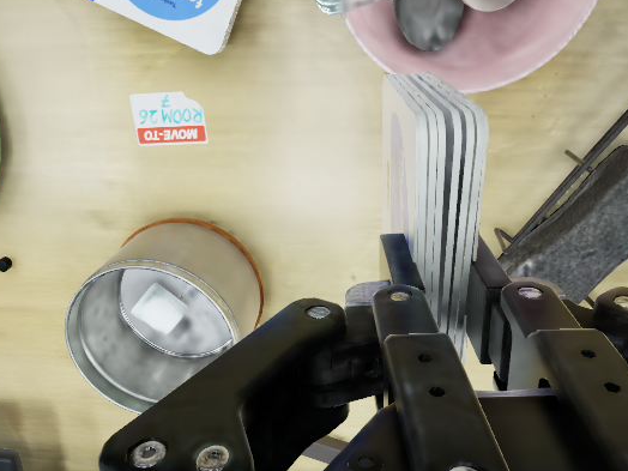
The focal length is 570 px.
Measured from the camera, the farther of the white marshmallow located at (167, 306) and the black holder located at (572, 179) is the white marshmallow.
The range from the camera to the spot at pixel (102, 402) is 49.4 cm.
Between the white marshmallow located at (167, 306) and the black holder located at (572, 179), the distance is 27.1 cm.
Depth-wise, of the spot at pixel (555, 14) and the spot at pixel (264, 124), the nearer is the spot at pixel (555, 14).
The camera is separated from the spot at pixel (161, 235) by 38.2 cm.
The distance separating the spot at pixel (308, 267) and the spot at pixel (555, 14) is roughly 22.7 cm.
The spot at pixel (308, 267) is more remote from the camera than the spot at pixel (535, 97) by 6.2 cm.
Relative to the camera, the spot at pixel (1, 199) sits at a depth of 43.0 cm.
